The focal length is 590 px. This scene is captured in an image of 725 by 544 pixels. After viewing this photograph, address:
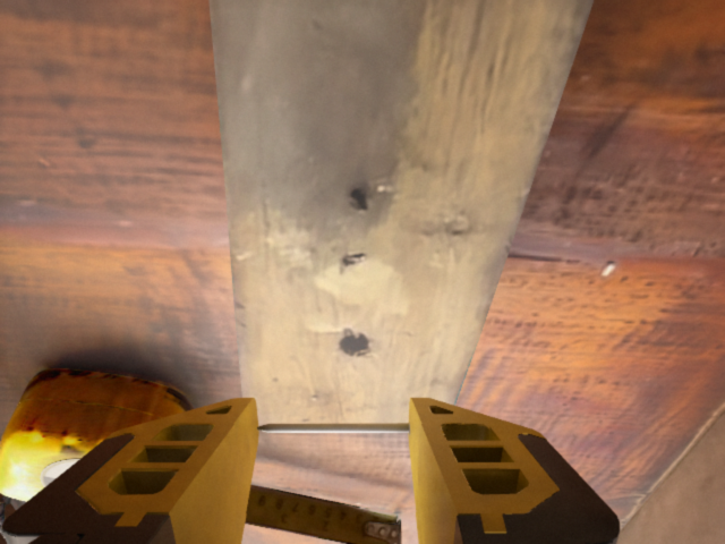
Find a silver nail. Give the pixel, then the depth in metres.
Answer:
[279,428], 0.156 metres

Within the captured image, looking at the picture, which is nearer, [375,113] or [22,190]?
[375,113]

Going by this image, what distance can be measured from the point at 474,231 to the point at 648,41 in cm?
8.9

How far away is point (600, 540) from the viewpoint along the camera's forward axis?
0.089 meters

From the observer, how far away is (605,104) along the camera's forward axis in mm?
195

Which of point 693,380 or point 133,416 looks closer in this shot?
point 133,416

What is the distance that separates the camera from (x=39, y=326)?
0.874 feet

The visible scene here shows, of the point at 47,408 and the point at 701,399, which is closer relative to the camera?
the point at 47,408

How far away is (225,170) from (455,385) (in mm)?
108

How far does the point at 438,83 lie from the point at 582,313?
0.171 metres

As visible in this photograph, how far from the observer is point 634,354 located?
283mm

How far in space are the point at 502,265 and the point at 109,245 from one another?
0.518ft

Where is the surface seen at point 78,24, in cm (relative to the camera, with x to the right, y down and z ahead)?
(-8.6, -7.5, 17.6)

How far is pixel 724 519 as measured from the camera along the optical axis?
31.2 centimetres

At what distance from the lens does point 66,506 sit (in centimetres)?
9.6

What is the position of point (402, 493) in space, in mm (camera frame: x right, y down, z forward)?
(26, 142, 374)

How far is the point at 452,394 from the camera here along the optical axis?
0.670 feet

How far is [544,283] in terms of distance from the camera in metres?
0.251
